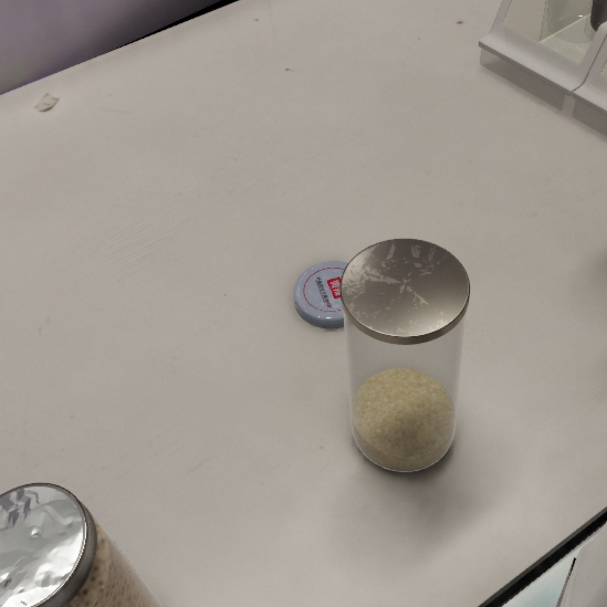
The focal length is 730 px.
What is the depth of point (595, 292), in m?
0.570
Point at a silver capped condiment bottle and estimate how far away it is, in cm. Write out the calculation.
Location: (398, 425)
Opposite edges: (348, 390), (458, 394)
Apparent size = √((458 - 348)² + (394 - 390)²) = 110 px
Actual size ≈ 6.6 cm
Depth = focal length × actual size / apparent size = 730 × 6.6 / 110 = 43.8 cm
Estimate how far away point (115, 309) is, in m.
0.604
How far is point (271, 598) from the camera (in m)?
0.440
